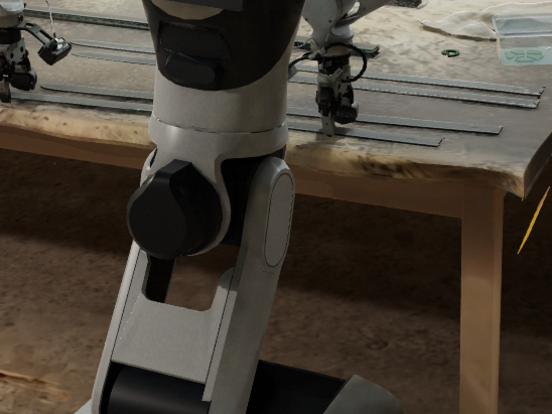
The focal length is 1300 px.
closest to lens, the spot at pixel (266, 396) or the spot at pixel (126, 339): the spot at pixel (126, 339)
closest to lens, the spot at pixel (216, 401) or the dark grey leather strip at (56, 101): the spot at pixel (216, 401)
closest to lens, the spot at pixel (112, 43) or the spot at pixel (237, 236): the spot at pixel (237, 236)
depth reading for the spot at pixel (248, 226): 2.1 m
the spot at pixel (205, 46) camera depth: 2.0 m
